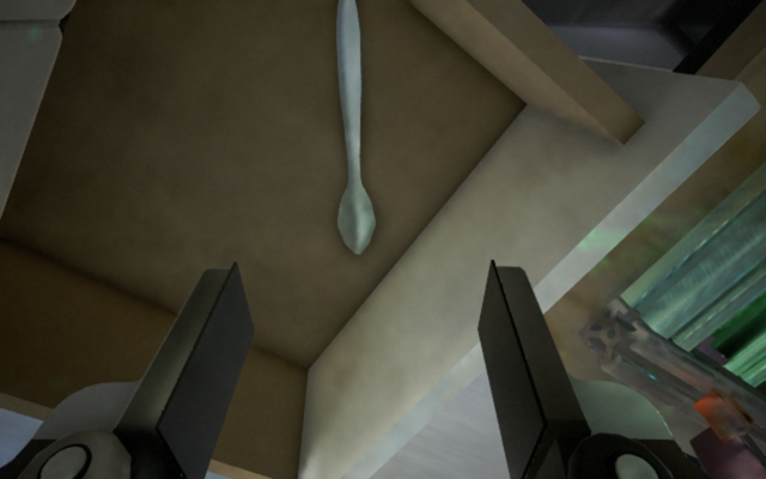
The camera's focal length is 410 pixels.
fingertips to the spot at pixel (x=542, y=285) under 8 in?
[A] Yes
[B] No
A
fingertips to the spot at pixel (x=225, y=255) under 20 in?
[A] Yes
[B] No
A
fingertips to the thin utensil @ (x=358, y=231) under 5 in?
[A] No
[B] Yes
A
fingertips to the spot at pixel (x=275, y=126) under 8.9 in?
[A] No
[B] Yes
B
